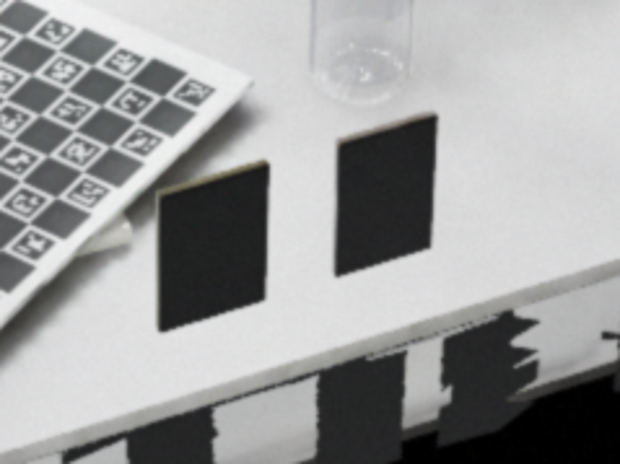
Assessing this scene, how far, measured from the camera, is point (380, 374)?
2518mm

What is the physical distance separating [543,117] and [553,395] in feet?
0.813

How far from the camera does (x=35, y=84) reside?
9.143 ft

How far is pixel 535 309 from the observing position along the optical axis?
8.407 feet

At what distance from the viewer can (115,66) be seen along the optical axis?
9.179ft

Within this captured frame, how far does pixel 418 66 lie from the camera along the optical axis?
2832mm

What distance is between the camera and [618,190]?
274.9cm

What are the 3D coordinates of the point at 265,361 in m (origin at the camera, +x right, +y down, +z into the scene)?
(-0.029, 0.084, 2.632)

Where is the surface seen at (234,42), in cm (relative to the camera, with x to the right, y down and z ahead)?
(-5.3, -13.3, 284.5)

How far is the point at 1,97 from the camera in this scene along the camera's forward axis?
277.8cm

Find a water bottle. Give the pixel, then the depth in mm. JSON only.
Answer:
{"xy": [346, 37], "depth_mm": 2750}

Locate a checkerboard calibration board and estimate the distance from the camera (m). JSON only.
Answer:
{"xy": [6, 151], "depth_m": 2.738}

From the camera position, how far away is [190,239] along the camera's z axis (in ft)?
7.724
